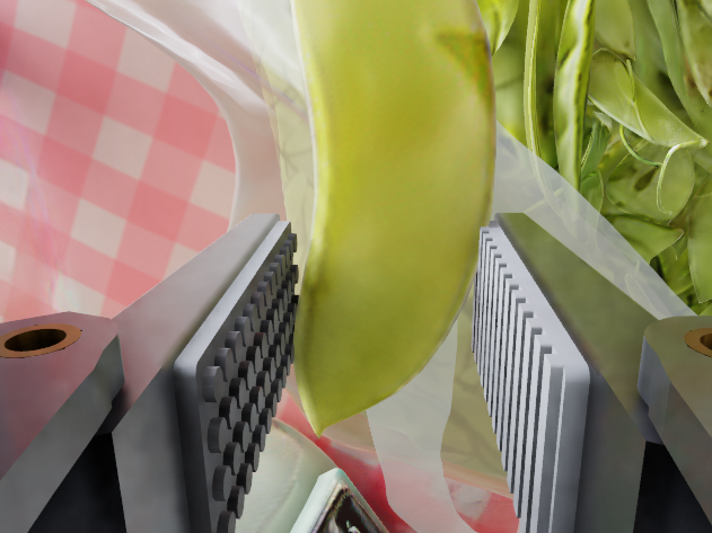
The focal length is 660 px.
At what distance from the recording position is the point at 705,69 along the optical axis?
0.241 meters

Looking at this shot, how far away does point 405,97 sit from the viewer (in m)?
0.096

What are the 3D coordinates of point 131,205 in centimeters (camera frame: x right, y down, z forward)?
(-14.9, -4.0, 44.0)

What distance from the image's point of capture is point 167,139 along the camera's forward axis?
42.0 cm

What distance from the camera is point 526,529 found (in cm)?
6.4

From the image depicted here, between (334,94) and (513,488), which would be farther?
(334,94)

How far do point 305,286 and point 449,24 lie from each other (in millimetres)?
44

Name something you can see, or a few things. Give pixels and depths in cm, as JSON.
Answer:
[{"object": "loose pea pod", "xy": [369, 121], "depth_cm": 9.8}]

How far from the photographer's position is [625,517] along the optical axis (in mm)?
45

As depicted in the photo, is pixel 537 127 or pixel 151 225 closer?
pixel 537 127

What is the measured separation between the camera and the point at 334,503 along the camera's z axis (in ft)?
1.214

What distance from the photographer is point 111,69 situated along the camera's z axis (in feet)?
1.365

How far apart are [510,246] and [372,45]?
3.6 centimetres

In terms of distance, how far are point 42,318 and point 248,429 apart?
0.027 m

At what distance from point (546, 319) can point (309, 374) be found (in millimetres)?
49

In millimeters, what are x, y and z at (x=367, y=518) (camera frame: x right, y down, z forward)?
(7, 150, 387)

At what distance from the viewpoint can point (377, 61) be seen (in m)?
0.097
